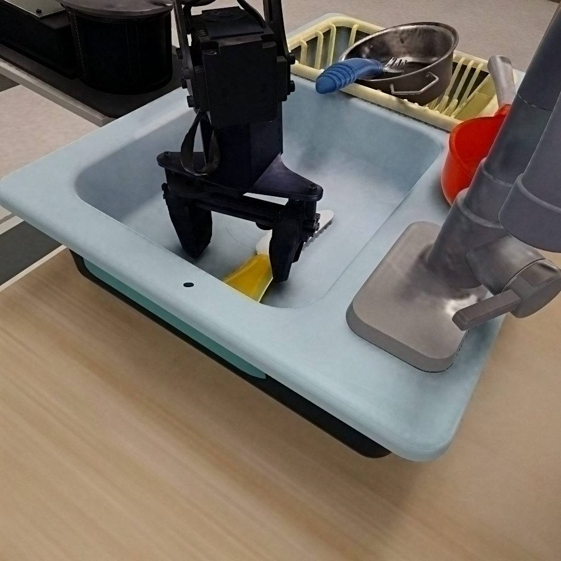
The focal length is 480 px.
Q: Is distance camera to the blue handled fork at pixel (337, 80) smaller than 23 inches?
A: yes
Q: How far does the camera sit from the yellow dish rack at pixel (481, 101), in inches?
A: 15.3 inches
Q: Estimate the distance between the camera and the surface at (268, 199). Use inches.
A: 14.5 inches
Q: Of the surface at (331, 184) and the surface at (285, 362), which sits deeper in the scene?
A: the surface at (331, 184)
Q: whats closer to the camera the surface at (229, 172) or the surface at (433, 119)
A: the surface at (229, 172)
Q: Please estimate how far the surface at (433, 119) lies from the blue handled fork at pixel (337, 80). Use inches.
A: 3.0 inches
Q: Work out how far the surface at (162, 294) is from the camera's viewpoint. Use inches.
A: 8.9 inches
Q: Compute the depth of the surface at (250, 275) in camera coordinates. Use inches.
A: 11.6 inches
